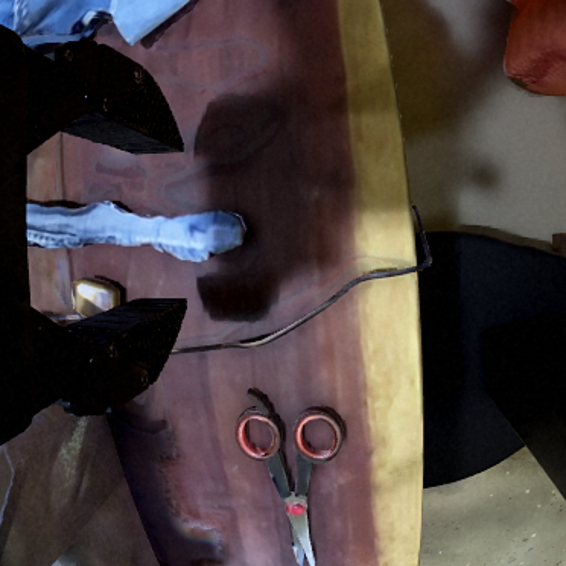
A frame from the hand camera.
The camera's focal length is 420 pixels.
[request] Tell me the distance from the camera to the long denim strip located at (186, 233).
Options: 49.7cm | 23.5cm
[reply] 23.5cm
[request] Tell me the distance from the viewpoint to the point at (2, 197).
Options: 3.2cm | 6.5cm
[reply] 6.5cm
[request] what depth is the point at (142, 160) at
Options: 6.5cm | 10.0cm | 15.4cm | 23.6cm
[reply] 23.6cm
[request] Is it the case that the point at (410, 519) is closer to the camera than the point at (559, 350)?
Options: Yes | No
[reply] Yes
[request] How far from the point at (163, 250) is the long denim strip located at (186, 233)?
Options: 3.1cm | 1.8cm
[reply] 1.8cm
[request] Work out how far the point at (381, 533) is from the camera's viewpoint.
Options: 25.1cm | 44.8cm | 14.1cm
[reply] 25.1cm
